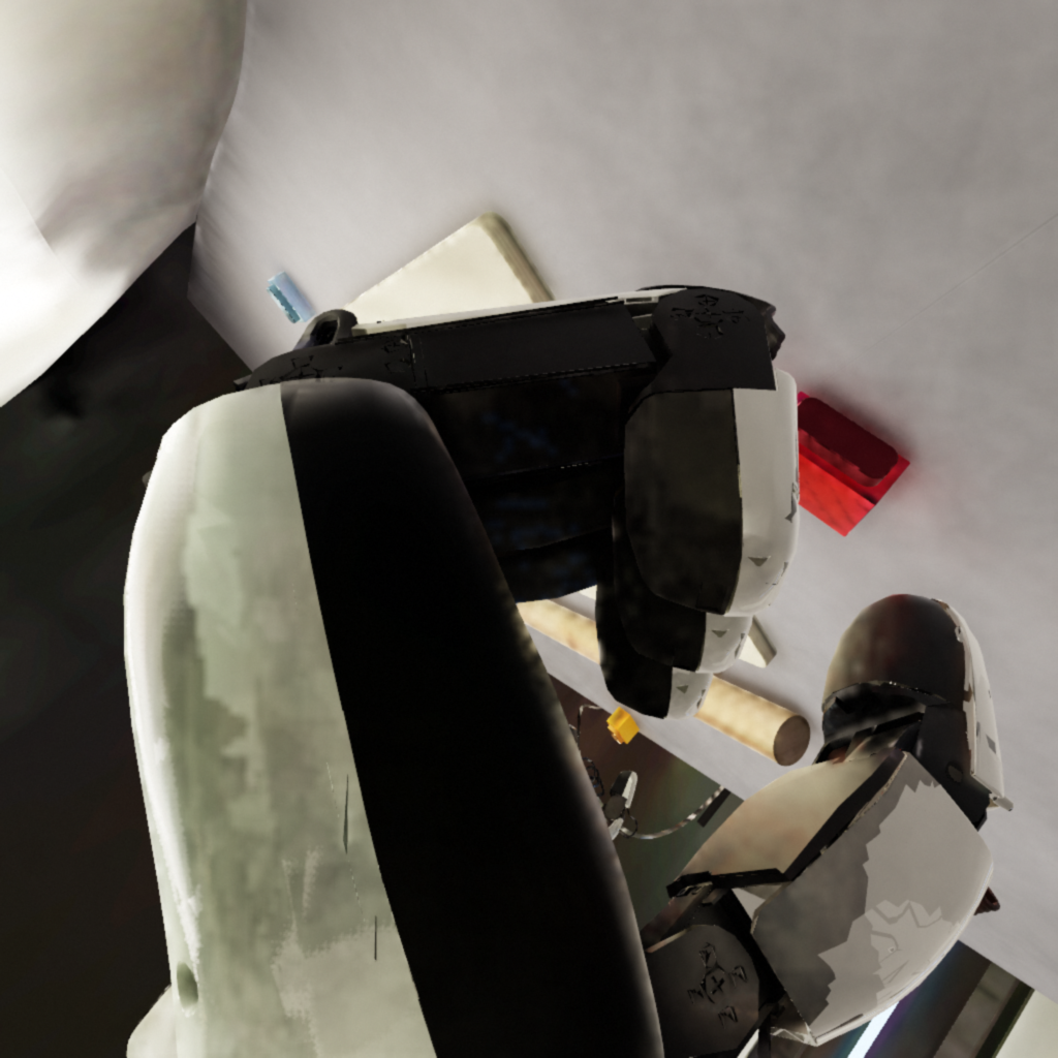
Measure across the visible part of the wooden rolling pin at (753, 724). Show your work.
True size ~ 2.6 cm
Opposite edges: (743, 744), (766, 699)
Size in the image = sqrt((766 - 743)**2 + (744 - 699)**2) = 51 px
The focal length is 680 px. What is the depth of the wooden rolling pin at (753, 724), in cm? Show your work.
Depth = focal length * true size / size in the image = 680 * 2.6 / 51 = 34.7 cm
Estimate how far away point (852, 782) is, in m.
0.12
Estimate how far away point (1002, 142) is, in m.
0.11
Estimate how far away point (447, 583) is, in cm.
6.2
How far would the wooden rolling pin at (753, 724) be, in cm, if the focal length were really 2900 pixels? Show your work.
Depth = focal length * true size / size in the image = 2900 * 2.6 / 51 = 147.8 cm
